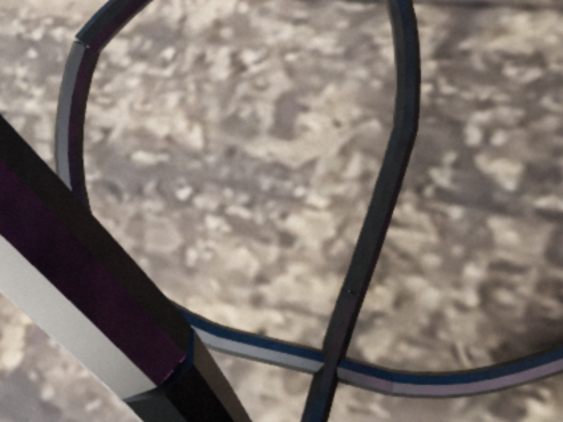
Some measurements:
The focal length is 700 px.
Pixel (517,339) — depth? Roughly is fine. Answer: Around 22 cm.
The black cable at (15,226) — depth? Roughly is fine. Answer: Around 4 cm.
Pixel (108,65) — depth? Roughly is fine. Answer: Around 32 cm.
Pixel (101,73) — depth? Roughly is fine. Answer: Around 33 cm.
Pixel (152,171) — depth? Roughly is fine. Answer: Around 30 cm.
